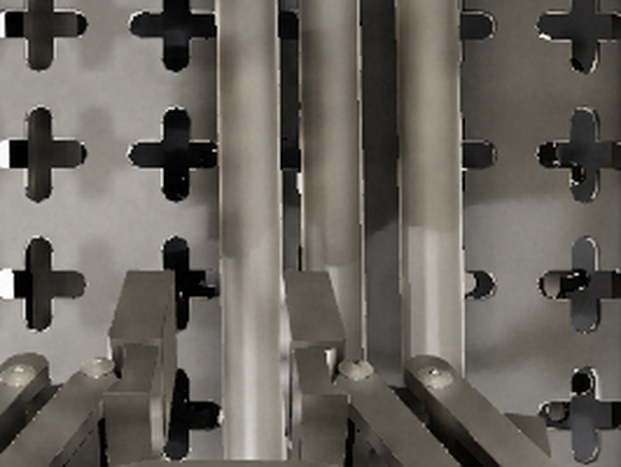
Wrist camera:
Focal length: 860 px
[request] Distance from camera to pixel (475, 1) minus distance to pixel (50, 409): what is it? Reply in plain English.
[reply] Roughly 3.0 inches farther from the camera.
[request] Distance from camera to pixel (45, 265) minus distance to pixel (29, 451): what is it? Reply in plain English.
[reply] Roughly 3.8 inches farther from the camera.
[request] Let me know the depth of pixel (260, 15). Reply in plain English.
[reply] Its depth is about 6.6 inches.
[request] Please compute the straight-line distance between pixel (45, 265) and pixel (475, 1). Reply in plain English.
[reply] approx 4.3 inches
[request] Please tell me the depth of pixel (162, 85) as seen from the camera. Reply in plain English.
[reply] 6.8 inches or so.
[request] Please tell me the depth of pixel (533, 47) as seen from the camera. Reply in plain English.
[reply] About 7.1 inches from the camera.
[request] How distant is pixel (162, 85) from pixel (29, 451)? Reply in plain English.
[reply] They're about 3.7 inches apart.
